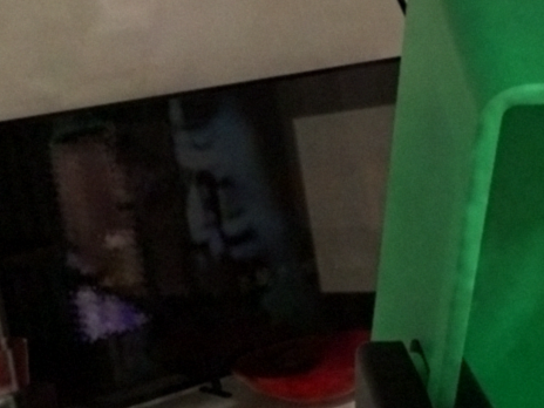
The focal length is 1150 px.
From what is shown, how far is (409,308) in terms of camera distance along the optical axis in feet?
0.561

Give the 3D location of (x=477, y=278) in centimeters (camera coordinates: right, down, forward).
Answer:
(3.6, 1.3, 20.5)

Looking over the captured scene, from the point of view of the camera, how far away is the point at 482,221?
0.121 m

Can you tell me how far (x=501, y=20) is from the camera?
0.123m

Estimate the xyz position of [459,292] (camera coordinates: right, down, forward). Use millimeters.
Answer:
(21, 10, 128)

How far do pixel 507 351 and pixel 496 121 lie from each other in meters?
0.113

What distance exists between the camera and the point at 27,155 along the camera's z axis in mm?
2103

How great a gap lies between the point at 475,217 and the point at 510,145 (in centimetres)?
6.9

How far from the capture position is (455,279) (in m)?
0.127

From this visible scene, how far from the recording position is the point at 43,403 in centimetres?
195.4

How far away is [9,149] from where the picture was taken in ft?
6.838

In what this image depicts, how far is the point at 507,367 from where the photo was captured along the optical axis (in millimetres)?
221

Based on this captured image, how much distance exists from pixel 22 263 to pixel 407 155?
198.4cm

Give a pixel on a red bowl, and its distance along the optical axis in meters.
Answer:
(299, 381), 2.090 meters
